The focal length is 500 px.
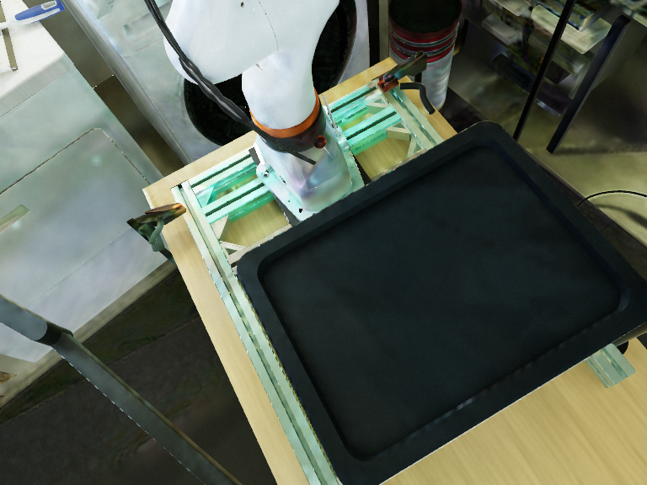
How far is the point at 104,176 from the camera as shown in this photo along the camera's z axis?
52.44 inches

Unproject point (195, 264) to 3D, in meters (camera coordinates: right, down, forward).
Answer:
(-0.249, 0.043, 0.977)

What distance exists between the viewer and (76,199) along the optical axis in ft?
4.338

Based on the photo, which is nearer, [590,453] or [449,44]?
[590,453]

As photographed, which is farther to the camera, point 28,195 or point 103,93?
point 103,93

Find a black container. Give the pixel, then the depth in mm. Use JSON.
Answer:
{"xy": [401, 326], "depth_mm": 692}

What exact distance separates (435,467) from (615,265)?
397 millimetres

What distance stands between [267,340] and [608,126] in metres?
1.656

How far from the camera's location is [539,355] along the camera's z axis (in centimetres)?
64.7

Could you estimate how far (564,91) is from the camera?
1.794 meters

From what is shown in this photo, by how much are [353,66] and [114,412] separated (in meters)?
1.380

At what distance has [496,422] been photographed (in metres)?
0.790

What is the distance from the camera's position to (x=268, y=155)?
2.908 ft

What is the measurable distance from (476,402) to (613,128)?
165.2 cm

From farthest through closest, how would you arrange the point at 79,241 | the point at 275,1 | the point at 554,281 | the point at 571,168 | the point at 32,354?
the point at 571,168 > the point at 32,354 > the point at 79,241 > the point at 554,281 > the point at 275,1

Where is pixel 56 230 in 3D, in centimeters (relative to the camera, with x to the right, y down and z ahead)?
(-71.8, -3.3, 135.2)

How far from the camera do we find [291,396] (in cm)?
81.1

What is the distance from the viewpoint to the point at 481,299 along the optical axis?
2.262ft
